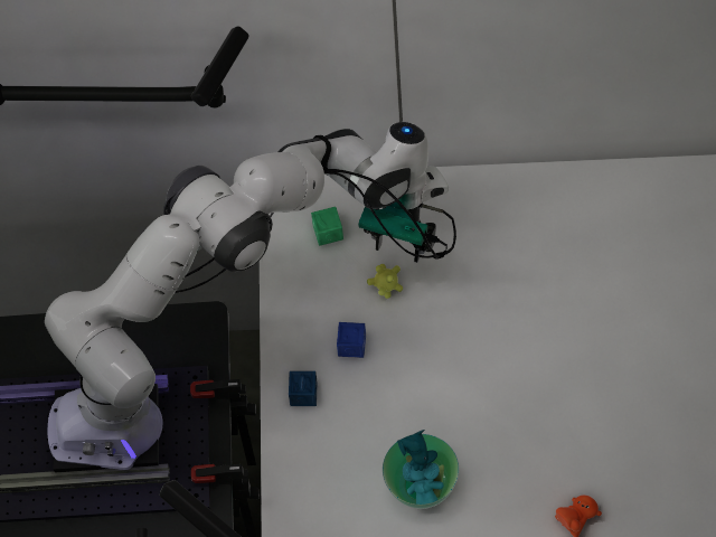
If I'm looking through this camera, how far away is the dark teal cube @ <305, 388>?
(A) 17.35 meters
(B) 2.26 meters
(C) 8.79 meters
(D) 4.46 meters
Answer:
(D) 4.46 meters
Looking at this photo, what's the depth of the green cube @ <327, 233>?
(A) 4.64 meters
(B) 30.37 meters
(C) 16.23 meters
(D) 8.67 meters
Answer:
(A) 4.64 meters
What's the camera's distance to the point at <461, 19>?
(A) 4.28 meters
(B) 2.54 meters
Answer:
(A) 4.28 meters
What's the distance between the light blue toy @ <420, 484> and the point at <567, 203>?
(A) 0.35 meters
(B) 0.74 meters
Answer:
(B) 0.74 meters
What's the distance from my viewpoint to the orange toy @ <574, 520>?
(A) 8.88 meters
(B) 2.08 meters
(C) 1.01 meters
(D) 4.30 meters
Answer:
(D) 4.30 meters
